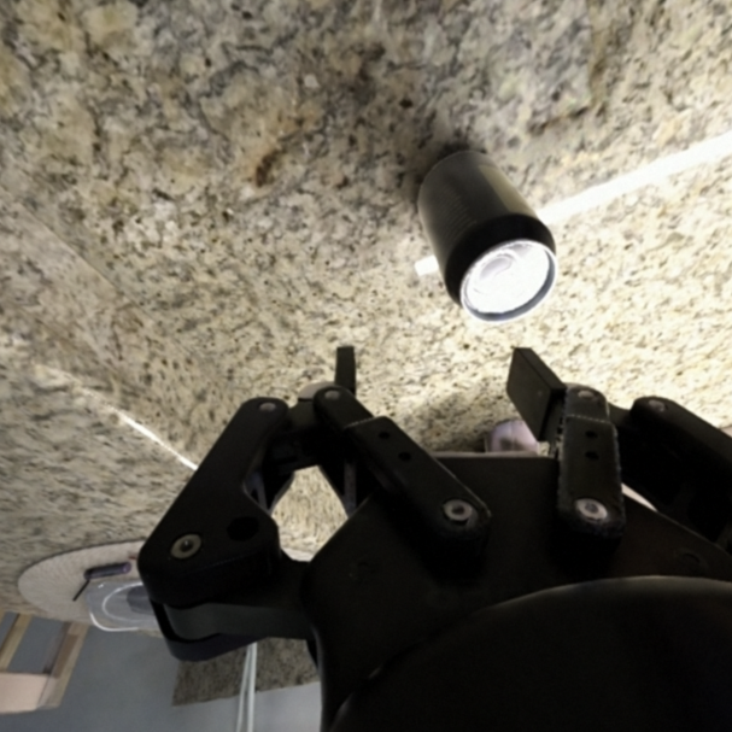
Prompt: does the black can at (x=473, y=233) sit closer to the lens than the clear plastic bag at (x=133, y=605) does
Response: yes

Prompt: How far is the surface at (x=224, y=193) from me, looking through this camera? A rough figure will do.
Response: The range from the camera to the surface at (x=224, y=193) is 30 centimeters.

Prompt: Determine the distance from the clear plastic bag at (x=133, y=605) to the black can at (x=473, y=233). A rough figure will do.
Response: Going straight from the clear plastic bag at (x=133, y=605) to the black can at (x=473, y=233) covers 61 centimeters.

Prompt: is the surface at (x=240, y=420) behind the surface at (x=147, y=10) depth-wise
Response: no

Prompt: What distance is the surface at (x=702, y=81) from the camera at? A rough figure will do.
Response: The range from the camera to the surface at (x=702, y=81) is 27 centimeters.

Prompt: depth of the surface at (x=602, y=28)
A rough figure will do.
Response: From the viewpoint of this photo, the surface at (x=602, y=28) is 25 centimeters away.

